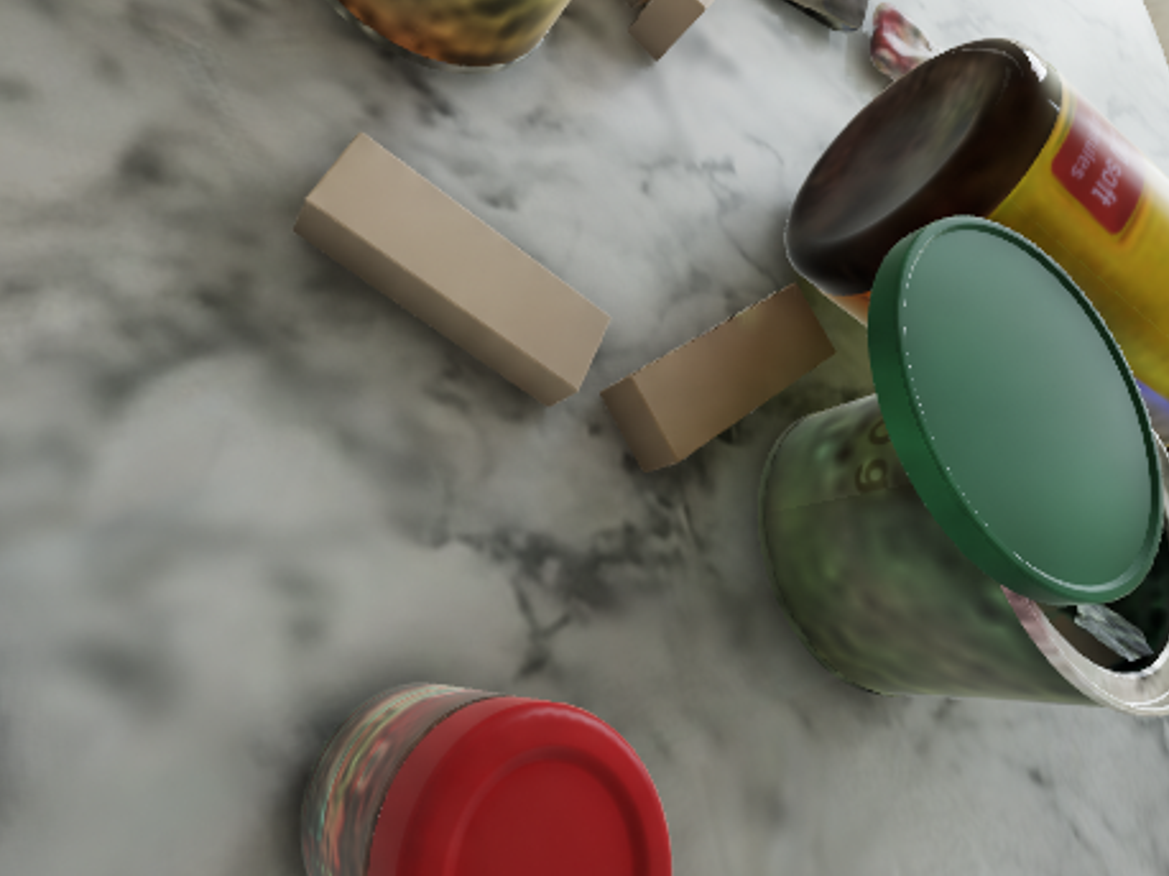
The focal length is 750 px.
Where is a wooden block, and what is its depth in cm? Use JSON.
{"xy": [715, 374], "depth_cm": 19.9}
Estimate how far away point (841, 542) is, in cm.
18.4
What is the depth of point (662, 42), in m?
0.24
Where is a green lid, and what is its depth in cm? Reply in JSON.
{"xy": [1032, 412], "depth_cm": 16.1}
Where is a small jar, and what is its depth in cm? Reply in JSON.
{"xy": [386, 731], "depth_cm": 12.5}
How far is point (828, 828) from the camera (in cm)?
18.9
